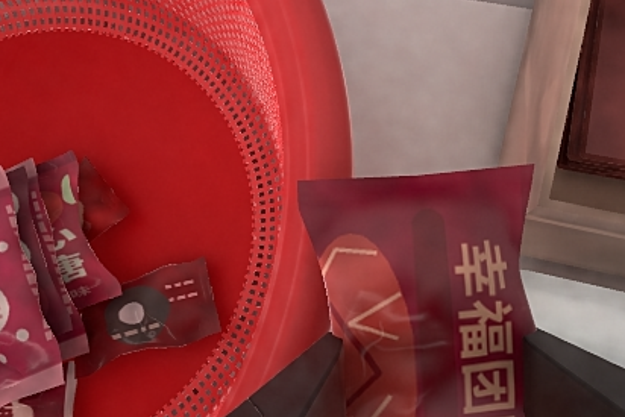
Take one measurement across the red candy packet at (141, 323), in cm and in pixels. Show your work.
True size ≈ 3.4 cm
Edge pixels: (128, 282), (149, 348)
Size in the image = √((149 − 128)² + (348 − 282)²) = 69 px
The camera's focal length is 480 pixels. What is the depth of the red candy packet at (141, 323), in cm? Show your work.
Depth = focal length × true size / size in the image = 480 × 3.4 / 69 = 23.7 cm
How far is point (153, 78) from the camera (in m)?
0.261
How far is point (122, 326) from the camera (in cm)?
22.5
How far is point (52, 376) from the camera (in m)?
0.193
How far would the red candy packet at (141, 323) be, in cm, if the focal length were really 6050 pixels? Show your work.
Depth = focal length × true size / size in the image = 6050 × 3.4 / 69 = 298.1 cm
